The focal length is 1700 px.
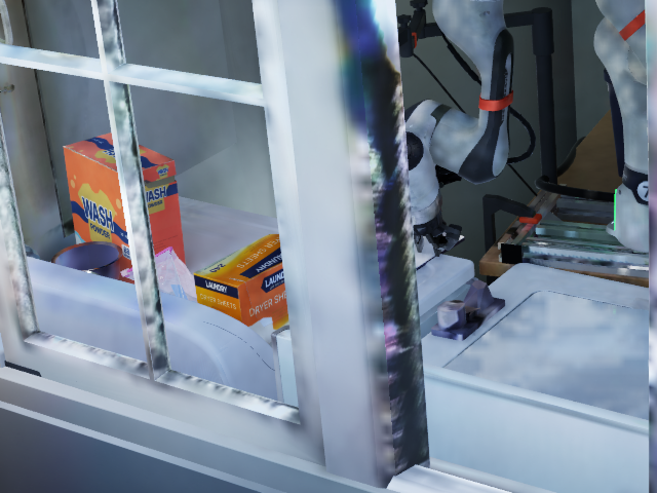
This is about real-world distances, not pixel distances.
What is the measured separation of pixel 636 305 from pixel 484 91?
438 millimetres

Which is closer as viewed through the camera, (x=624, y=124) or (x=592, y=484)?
(x=592, y=484)

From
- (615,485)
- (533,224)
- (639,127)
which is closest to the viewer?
(615,485)

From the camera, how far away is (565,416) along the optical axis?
2156 mm

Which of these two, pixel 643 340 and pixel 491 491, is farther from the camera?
pixel 643 340

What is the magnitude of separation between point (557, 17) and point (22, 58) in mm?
2930

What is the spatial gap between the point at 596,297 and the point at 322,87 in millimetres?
1104

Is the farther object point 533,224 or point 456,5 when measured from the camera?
point 533,224

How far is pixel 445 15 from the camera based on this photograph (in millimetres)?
2667

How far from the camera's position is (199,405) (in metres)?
2.197

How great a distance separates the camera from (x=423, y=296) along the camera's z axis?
2884 millimetres

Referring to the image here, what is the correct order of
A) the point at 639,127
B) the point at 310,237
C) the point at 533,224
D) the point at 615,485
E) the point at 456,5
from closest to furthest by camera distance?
the point at 310,237 → the point at 615,485 → the point at 456,5 → the point at 639,127 → the point at 533,224

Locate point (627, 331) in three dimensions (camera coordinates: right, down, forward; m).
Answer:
(0.474, 0.134, 2.691)

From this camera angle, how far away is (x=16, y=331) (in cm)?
237.7

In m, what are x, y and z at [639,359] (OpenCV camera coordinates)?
(0.475, 0.173, 2.599)

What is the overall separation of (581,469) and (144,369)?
58.7 centimetres

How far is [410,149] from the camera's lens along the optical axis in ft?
8.903

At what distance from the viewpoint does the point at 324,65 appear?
1.836 meters

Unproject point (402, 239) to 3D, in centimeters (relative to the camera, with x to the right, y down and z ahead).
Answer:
(8.4, -0.8, 192.8)

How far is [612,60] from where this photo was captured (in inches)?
111.16

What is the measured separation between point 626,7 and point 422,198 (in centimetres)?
44.7

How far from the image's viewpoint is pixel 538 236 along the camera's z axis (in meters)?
3.053

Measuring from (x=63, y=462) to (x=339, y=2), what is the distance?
88.2cm
